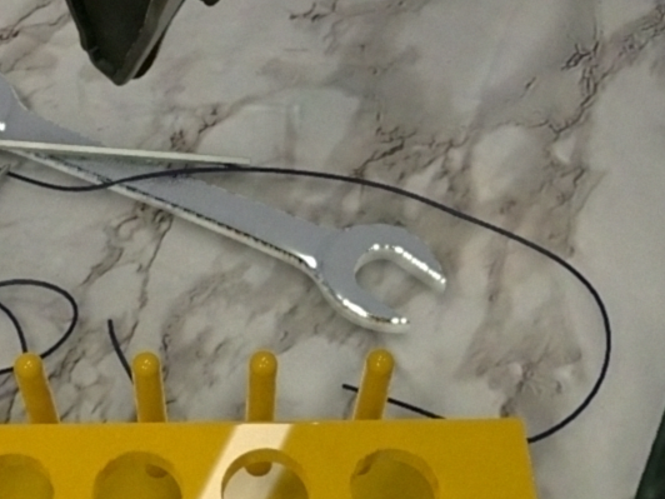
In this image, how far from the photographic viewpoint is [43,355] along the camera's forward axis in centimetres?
39.4

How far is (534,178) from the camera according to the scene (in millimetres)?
464

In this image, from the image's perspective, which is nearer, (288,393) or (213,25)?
(288,393)

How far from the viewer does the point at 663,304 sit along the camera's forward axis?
1.421 feet

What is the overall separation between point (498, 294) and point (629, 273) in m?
0.05

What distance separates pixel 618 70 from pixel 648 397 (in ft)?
0.52

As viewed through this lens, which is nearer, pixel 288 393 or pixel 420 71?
pixel 288 393

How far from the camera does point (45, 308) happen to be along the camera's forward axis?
0.41 meters

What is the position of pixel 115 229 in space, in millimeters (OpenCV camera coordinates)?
(-84, -8, 434)

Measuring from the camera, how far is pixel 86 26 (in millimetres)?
302

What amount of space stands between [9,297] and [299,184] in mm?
122

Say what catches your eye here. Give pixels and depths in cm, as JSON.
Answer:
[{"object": "dark cord", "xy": [184, 171], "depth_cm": 44.0}, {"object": "silver wrench", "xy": [348, 253], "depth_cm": 42.4}]

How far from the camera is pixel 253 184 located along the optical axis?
451mm

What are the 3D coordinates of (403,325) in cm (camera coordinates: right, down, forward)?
(2.5, 2.8, 41.0)

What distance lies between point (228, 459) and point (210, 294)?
14.4cm

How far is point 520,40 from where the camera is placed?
0.51 meters

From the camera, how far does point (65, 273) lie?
1.378ft
